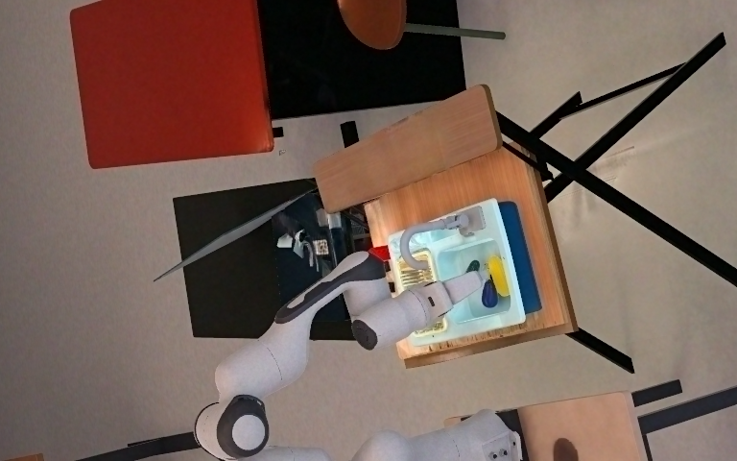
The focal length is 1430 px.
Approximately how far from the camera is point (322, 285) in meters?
2.904

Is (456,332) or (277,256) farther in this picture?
(277,256)

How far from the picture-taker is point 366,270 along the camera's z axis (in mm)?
2913

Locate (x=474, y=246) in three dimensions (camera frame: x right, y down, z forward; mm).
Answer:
(229, 34, 3093)

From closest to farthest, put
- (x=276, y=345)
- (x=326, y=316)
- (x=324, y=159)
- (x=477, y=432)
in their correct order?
(x=276, y=345)
(x=477, y=432)
(x=324, y=159)
(x=326, y=316)

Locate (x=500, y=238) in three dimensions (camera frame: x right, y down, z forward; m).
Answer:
(0.270, 0.017, 2.934)

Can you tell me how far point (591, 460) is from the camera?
2.955 meters

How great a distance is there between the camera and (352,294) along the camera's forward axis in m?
2.934

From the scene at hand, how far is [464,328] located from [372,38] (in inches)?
41.57

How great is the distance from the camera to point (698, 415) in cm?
299.1

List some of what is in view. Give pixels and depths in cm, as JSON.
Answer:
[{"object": "grey faucet spout", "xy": [450, 220], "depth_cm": 297.4}, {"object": "stool", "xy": [376, 19], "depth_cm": 379.0}]

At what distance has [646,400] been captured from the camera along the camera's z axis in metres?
3.637

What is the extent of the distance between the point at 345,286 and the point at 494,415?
1.569 ft

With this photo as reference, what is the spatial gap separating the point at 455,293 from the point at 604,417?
1.300 ft

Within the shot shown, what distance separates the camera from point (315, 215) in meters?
3.702

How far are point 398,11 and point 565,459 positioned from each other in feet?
4.268

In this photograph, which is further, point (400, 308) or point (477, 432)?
point (477, 432)

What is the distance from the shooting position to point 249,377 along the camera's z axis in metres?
2.808
